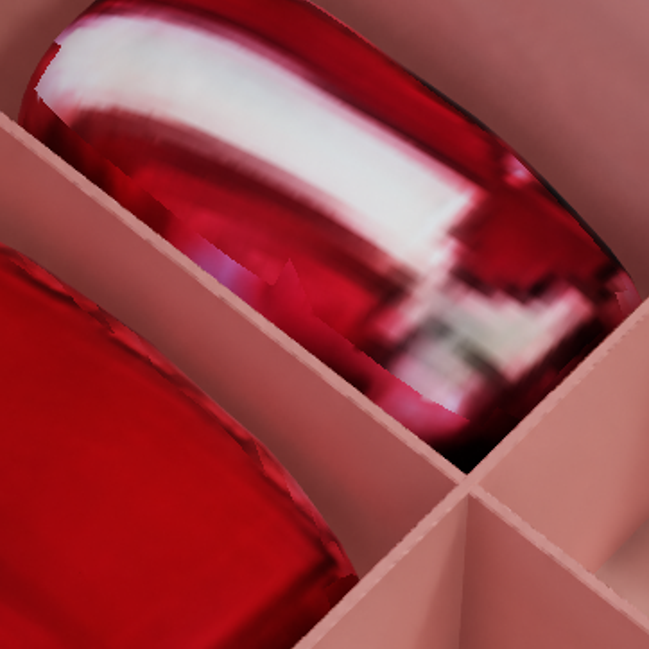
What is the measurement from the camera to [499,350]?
0.471 m

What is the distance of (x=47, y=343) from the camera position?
470 mm

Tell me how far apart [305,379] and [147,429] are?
0.068 ft

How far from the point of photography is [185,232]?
482 mm

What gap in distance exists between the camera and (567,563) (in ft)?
1.450

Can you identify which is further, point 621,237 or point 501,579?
point 621,237

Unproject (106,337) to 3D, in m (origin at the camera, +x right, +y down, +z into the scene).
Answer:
(-0.028, 0.002, 0.474)

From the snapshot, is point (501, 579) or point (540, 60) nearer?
point (501, 579)

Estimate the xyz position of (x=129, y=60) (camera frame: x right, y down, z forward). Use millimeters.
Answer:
(-26, -35, 490)

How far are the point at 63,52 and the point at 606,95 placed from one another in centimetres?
7.3

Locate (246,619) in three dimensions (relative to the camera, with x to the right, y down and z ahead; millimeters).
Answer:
(-10, 36, 454)

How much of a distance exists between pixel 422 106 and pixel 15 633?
92 millimetres

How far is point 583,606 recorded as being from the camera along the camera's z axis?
17.54 inches

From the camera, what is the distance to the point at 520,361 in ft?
1.547

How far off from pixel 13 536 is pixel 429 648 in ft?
0.189

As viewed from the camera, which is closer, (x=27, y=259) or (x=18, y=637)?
(x=18, y=637)

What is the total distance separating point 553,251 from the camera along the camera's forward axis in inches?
18.81

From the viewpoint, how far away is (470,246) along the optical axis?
0.475 metres

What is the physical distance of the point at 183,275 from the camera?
0.465 meters

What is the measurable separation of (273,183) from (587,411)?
51 mm
